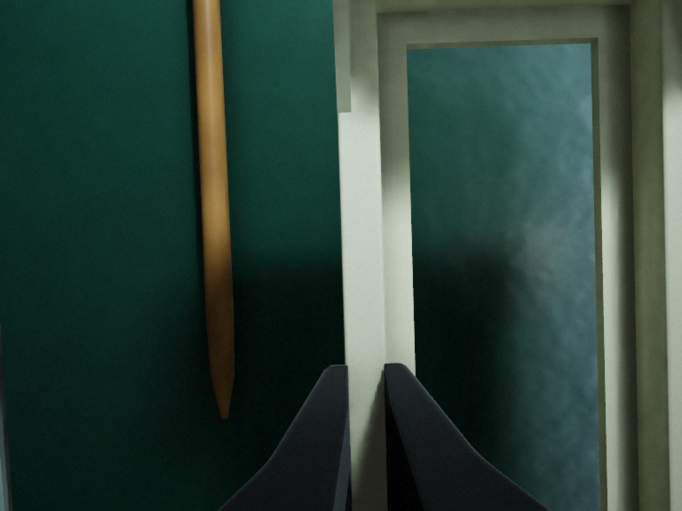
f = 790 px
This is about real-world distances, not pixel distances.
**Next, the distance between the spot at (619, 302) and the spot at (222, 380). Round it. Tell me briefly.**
My estimate is 4 in.

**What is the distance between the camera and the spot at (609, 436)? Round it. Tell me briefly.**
5 in from the camera.

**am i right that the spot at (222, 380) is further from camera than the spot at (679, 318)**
yep

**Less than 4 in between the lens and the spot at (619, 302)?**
nope

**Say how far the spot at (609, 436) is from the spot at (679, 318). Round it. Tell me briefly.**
I'd say 1 in.

